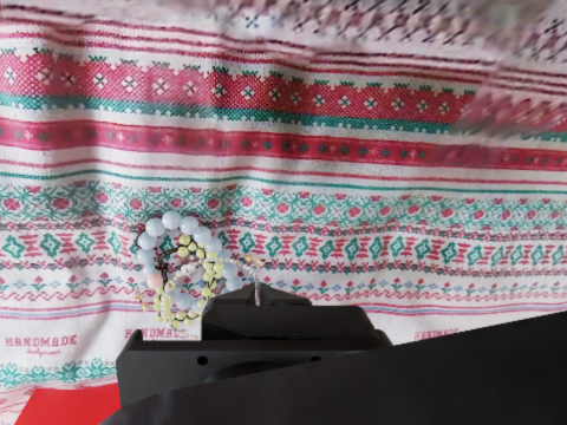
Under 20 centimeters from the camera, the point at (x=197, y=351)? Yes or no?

Yes

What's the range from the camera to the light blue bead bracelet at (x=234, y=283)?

21.1 centimeters

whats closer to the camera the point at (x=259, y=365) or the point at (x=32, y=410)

The point at (x=259, y=365)

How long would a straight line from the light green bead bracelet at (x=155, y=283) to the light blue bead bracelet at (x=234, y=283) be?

5.1 centimeters

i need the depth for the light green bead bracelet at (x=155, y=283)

18.8 centimeters

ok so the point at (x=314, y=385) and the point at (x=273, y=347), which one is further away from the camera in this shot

The point at (x=273, y=347)

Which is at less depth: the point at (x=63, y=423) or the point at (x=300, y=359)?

The point at (x=300, y=359)

